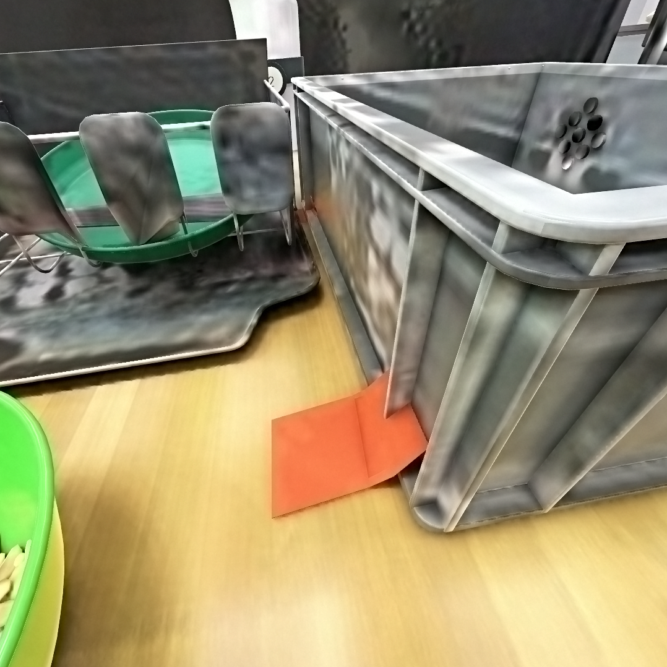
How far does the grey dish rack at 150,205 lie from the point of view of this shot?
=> ~17.4 cm
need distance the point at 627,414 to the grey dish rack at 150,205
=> ~21.8 cm
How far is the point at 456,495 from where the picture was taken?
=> ~11.8 cm
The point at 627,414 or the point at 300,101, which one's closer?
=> The point at 627,414
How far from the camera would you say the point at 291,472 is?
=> ~15.3 cm
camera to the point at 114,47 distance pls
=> ~34.7 cm
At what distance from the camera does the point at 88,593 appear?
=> ~12.0 cm
